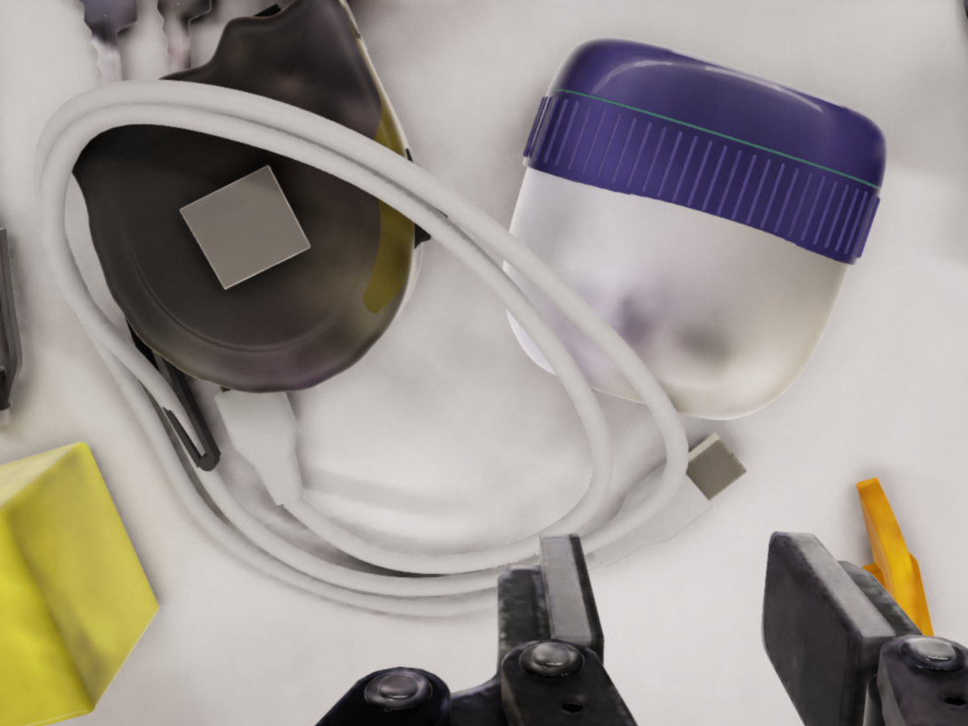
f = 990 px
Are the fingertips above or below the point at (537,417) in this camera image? below
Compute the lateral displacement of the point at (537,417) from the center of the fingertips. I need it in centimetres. 1.8 to the left
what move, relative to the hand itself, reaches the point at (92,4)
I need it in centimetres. 11.6 to the left; 9.8 up; 8.3 forward
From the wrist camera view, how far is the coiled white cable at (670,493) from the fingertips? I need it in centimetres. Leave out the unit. 5.6
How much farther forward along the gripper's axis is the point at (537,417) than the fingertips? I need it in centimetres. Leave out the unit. 8.8
